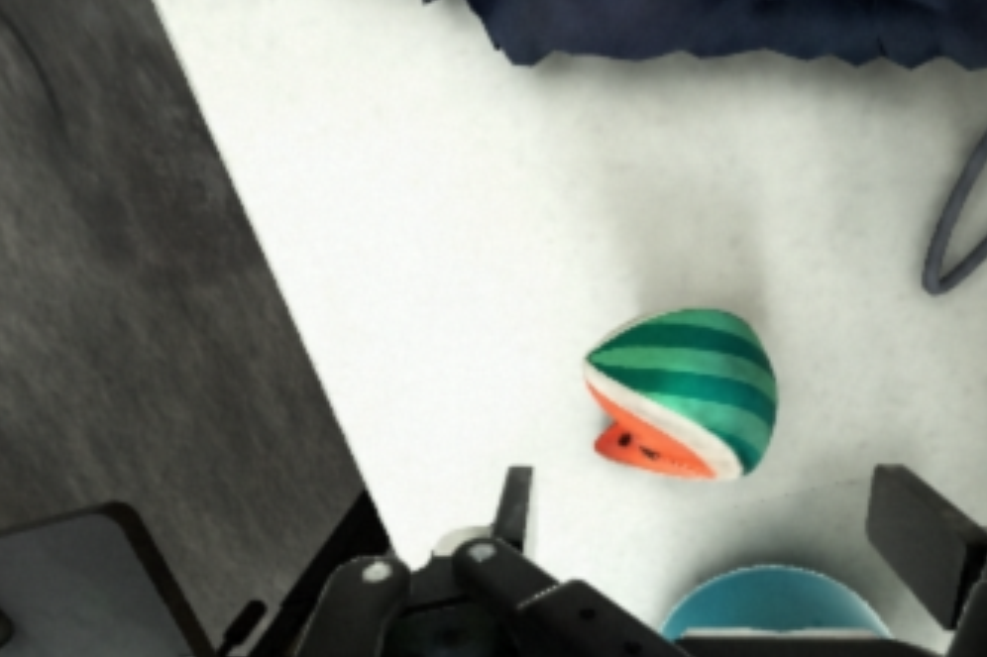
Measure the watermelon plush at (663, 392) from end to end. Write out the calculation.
True size ≈ 6.3 cm
Endpoints: (591, 392), (778, 392)
Apparent size = 778 - 591 = 187 px
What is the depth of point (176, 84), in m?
1.054
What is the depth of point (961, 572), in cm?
11.7
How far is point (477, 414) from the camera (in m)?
0.266
